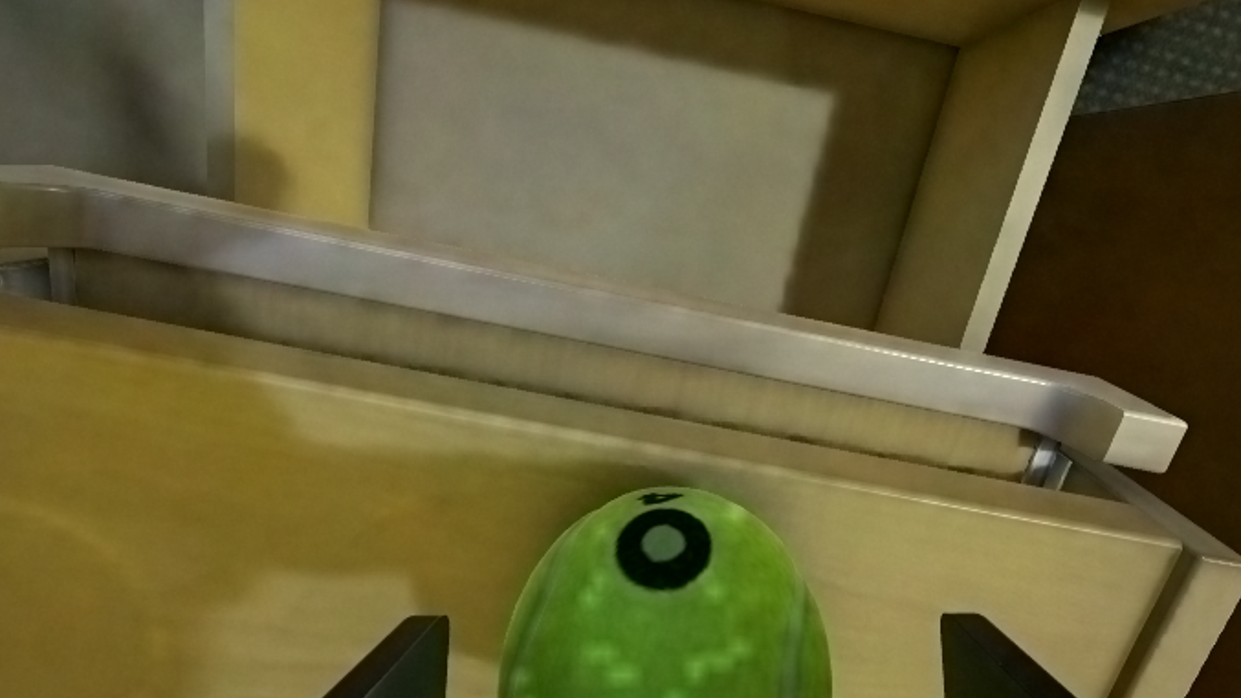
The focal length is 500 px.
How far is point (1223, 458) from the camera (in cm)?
23.5
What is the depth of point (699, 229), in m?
0.296
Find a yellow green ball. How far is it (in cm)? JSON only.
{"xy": [647, 693], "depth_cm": 7.6}
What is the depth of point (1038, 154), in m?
0.201
